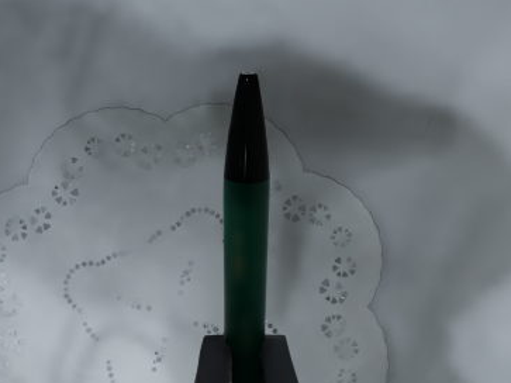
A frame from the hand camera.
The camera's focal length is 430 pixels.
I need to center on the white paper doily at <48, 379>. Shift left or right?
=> left
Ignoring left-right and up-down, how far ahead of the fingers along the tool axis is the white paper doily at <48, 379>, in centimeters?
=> roughly 11.3 cm
